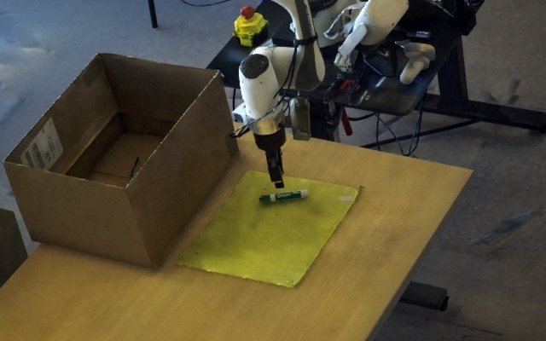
Query: Estimate the distance from the camera to the brown cardboard box at (144, 106).
(1) 13.4 feet
(2) 6.1 feet
(3) 2.8 feet
Result: 1
Query: distance from camera to the spot at (50, 216)?
(1) 5.7 feet
(2) 12.5 feet
(3) 27.2 feet
Result: 2
Query: Which of these is closer to the viewer: the white vr controller at (416, 51) or the spot at (344, 297)?
(1) the white vr controller at (416, 51)
(2) the spot at (344, 297)
Result: 2
Query: If you measured straight from the brown cardboard box at (144, 106) to the yellow cloth at (278, 240) with a ruler, what would you get?
(1) 1.1 feet
(2) 3.3 feet
(3) 1.9 feet
Result: 3
Query: Is the separation between the yellow cloth at (278, 240) and the camera under 20 feet?
(1) Yes
(2) No
Result: 1
Query: How far from the camera would you say the green marker at (287, 195) is?
(1) 24.8 feet
(2) 12.7 feet
(3) 48.6 feet
(4) 6.5 feet
Result: 2
